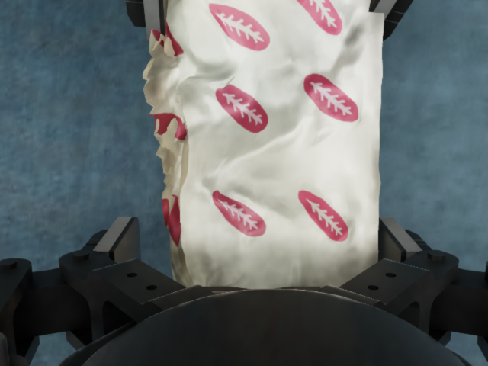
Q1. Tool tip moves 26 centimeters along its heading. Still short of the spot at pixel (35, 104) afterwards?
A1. No

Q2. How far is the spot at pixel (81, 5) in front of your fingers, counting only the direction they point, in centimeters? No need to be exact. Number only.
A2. 13

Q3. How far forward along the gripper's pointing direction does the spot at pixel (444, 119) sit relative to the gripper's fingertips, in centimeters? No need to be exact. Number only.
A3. 8

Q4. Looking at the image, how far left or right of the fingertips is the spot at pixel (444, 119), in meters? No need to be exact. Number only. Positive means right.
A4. +0.10

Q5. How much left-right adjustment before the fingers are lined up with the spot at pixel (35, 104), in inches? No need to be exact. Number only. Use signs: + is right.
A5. -5

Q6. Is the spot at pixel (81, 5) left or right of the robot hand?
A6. left

